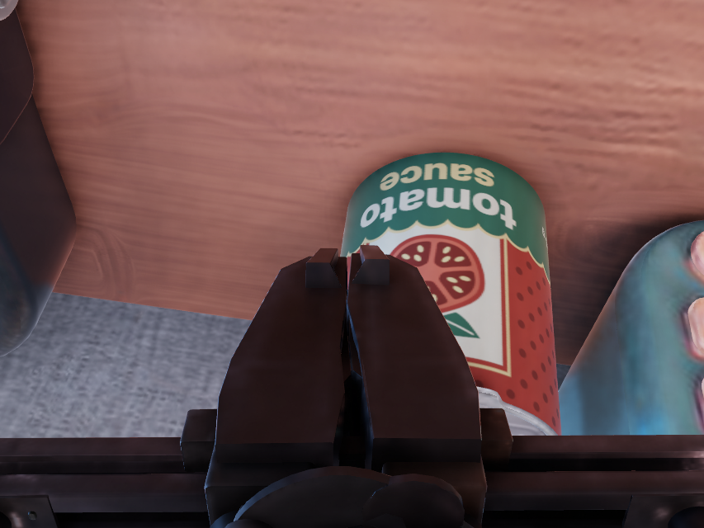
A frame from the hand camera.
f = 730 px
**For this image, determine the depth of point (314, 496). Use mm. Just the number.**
81

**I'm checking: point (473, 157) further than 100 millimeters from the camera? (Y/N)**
Y.

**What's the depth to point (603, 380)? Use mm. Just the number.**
214

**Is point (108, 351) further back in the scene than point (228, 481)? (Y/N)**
Y.

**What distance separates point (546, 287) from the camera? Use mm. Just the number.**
205

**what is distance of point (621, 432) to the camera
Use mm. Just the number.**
193

